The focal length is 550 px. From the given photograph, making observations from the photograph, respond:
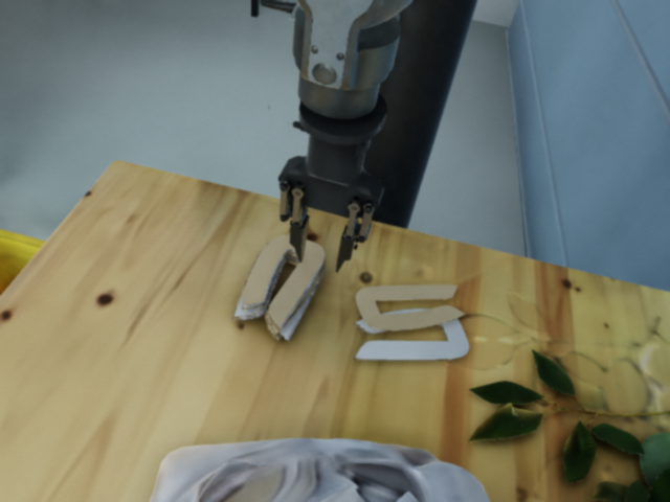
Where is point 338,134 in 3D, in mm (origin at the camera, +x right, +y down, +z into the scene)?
(3, -85, 403)

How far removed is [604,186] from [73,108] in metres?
1.758

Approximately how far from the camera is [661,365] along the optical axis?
23.89 inches

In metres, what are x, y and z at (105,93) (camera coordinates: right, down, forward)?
(-0.865, -0.593, 2.076)

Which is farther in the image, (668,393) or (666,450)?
(668,393)

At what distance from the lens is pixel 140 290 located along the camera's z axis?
1.928 feet

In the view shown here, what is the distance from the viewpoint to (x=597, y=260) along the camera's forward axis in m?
1.228

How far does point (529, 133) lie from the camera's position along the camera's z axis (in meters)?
2.032

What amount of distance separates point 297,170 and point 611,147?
1.063 m

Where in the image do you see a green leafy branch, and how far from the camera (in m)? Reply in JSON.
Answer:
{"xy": [509, 393], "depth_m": 0.553}

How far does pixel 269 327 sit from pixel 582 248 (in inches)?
39.60

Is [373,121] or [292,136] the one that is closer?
[373,121]

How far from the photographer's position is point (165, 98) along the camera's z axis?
2.103 metres

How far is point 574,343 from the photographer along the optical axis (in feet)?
2.010

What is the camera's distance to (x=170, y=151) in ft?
6.196

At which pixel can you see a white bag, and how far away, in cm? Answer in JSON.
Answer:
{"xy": [190, 465], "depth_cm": 41.7}

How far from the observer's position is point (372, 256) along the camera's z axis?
666 mm

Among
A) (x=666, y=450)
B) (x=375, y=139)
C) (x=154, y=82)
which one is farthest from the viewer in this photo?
(x=154, y=82)

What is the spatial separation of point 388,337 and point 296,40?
1.065 ft
